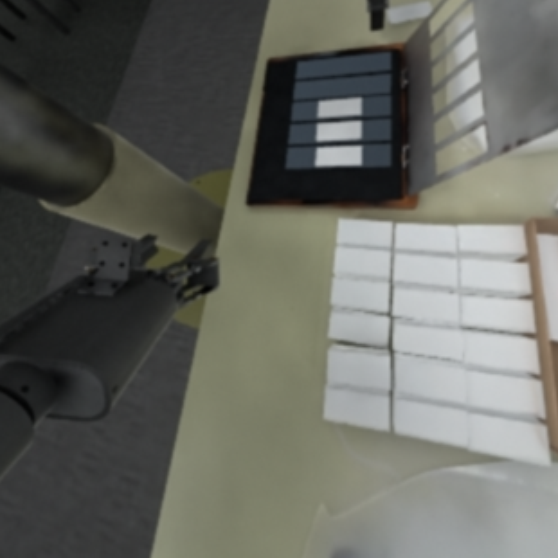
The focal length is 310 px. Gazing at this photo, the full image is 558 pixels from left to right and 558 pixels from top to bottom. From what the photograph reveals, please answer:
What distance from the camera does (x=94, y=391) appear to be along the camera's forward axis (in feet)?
0.657

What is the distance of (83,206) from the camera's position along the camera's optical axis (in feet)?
1.528

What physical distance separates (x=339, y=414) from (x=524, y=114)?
0.378 metres

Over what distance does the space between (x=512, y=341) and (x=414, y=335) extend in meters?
0.104

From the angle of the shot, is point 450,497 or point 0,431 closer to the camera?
point 0,431

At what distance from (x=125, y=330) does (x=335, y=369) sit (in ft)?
0.859

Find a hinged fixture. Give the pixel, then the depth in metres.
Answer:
[551,11], 0.218 metres

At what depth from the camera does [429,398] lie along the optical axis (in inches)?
15.47

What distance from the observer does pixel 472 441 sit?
36.1cm

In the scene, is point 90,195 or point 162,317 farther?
point 90,195

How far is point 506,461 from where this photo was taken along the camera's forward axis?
1.274ft

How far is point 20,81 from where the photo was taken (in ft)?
1.112

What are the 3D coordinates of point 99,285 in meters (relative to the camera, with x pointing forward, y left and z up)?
(0.253, 0.136, 0.003)

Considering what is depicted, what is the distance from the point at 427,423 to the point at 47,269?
1977 millimetres

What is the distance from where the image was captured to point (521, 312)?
0.351 metres

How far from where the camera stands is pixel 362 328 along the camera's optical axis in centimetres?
40.6

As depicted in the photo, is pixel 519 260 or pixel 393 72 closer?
pixel 519 260

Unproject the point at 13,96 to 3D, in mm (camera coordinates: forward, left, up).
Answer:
(326, 298, 213)
